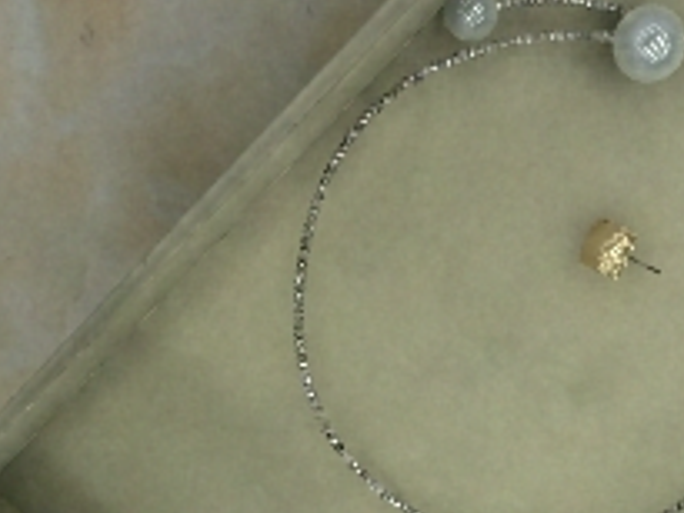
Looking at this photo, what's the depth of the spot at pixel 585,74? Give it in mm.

197 mm.

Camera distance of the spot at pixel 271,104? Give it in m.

0.315 m.

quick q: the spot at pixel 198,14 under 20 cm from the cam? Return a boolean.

False

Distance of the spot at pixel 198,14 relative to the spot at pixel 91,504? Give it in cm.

16.1 cm.

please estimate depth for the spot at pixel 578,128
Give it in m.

0.198 m.

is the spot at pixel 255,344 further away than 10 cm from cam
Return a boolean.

True

